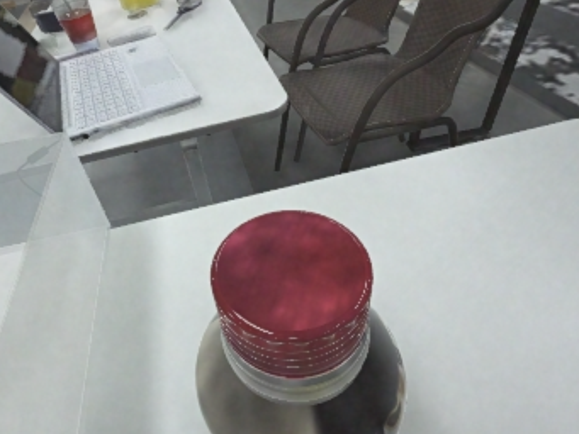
If I'm looking through this camera, how far away is the laptop at (x=43, y=90)?
A: 12.2 inches B: 88.7 inches C: 45.8 inches D: 23.7 inches
D
Is the chair at (x=364, y=87) more distant from the camera than 100 inches?
A: No B: Yes
A
Not the pixel distance, the real one: how far is the laptop at (x=43, y=90) from pixel (x=578, y=216)?
A: 61.4 inches B: 29.0 inches C: 42.2 inches
B
